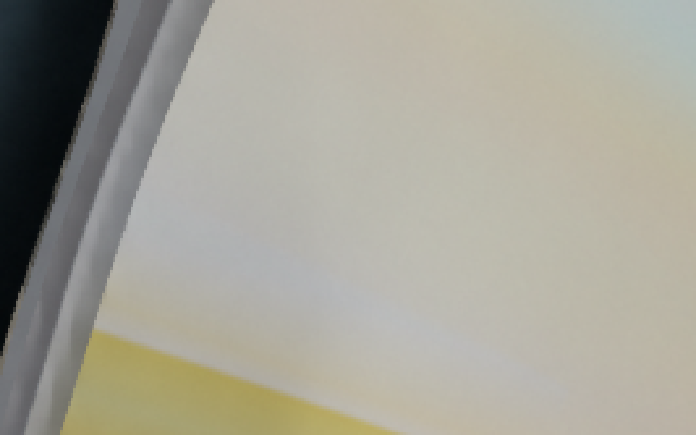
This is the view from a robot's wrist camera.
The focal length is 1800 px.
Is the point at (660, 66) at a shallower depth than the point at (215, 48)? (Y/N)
N

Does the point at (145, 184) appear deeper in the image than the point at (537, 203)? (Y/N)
N

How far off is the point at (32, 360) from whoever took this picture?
17.9 centimeters

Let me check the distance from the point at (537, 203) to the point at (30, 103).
6.0 centimeters

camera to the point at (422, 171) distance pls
19.8 centimeters

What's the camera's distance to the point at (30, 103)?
20.2 centimeters

